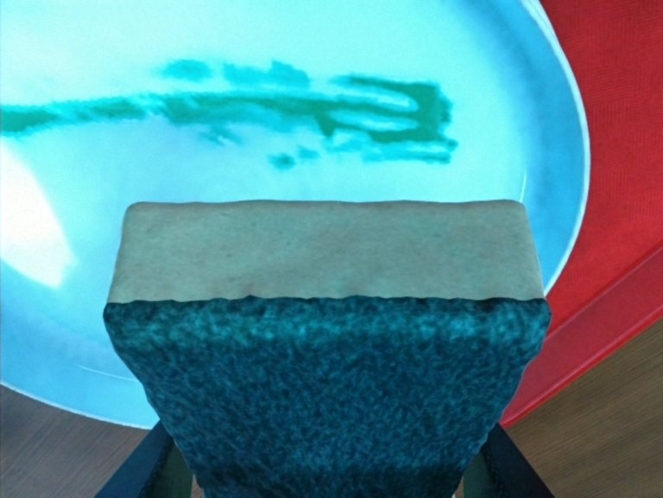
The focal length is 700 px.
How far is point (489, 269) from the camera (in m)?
0.088
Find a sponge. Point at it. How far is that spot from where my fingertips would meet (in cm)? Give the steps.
Where the fingertips would meet: pixel (327, 453), depth ≈ 12.5 cm
Sponge: pixel (251, 374), depth ≈ 8.7 cm
Ahead = object depth - fingertip depth = 8.7 - 12.5 = -3.8 cm
Right of the fingertips ≈ -0.9 cm
Down from the fingertips ≈ -2.1 cm
Distance = sqrt(ahead^2 + right^2 + down^2) = sqrt((-3.8)^2 + (-0.9)^2 + (-2.1)^2) = 4.4 cm
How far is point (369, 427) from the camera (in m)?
0.096
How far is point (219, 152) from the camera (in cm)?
18.0
